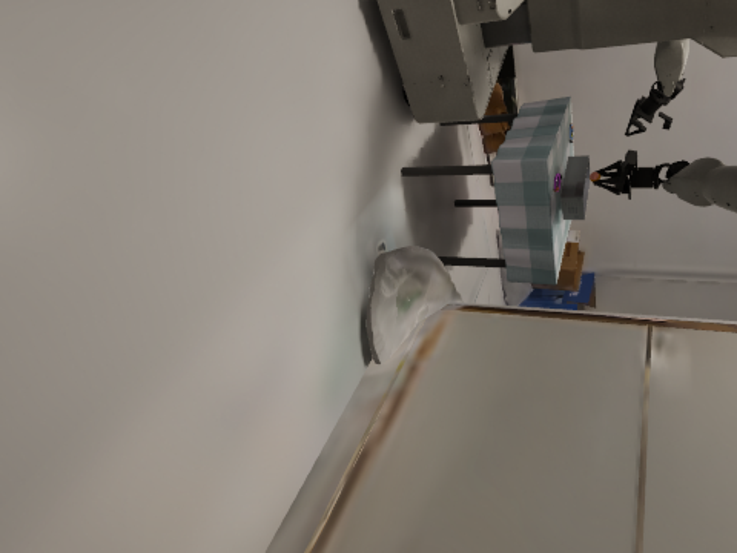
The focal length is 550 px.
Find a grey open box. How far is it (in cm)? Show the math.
Position in the image: (575, 203)
Endpoints: (575, 156), (575, 219)
Size in pixels = 219 - 156 = 63 px
True size ≈ 20.6 cm
Depth = focal length * true size / size in pixels = 550 * 20.6 / 63 = 179.8 cm
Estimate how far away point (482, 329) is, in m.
1.540
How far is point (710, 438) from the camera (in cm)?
113.8
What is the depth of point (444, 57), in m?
1.413
